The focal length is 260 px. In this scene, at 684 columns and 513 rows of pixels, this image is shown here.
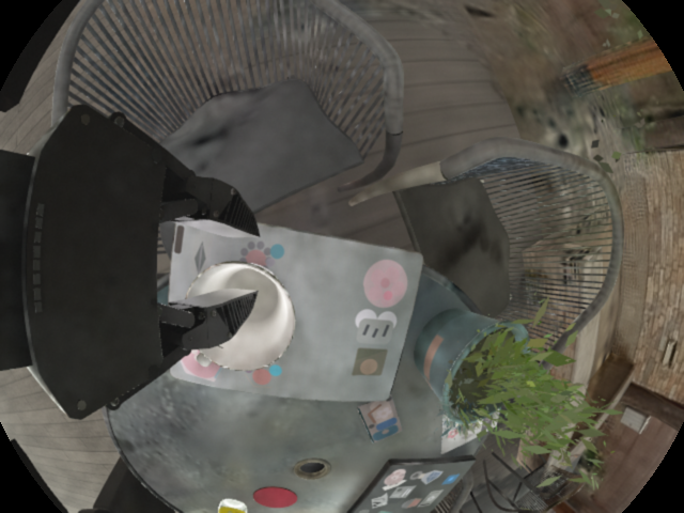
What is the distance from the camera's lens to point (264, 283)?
27.7cm

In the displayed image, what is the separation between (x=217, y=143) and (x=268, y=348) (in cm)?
53.0

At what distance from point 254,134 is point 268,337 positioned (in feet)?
1.649

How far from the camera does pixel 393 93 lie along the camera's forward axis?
347 millimetres

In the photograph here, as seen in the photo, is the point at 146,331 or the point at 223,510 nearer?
the point at 146,331

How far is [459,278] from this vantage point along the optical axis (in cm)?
70.0

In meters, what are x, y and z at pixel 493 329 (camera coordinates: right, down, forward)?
(0.167, 0.081, 0.248)

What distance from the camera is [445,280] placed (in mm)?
354

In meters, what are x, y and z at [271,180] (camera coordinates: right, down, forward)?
(-0.162, -0.177, 0.575)

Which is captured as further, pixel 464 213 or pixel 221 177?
pixel 464 213

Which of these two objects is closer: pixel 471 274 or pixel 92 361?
pixel 92 361

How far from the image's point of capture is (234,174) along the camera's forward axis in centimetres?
55.6

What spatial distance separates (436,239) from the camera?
67.1 centimetres

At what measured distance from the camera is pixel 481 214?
27.17 inches

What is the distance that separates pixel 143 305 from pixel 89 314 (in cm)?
2.1

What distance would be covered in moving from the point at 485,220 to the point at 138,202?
807mm

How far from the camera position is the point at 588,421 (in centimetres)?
11.4
